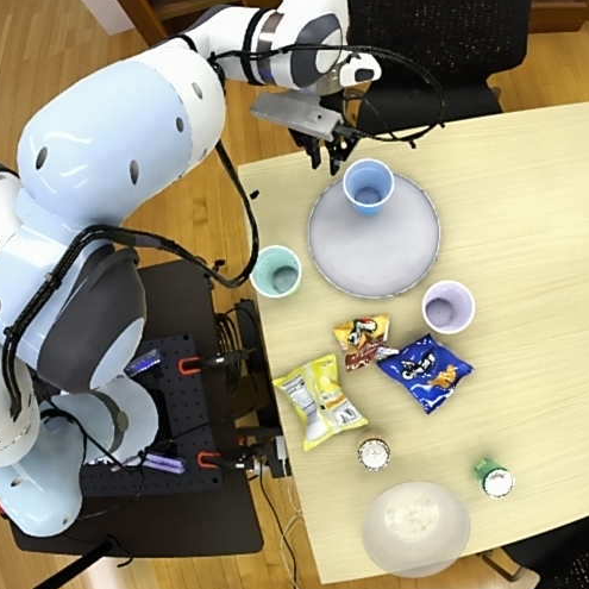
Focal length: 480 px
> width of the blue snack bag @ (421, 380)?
12.6 cm.
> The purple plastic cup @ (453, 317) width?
9.4 cm.
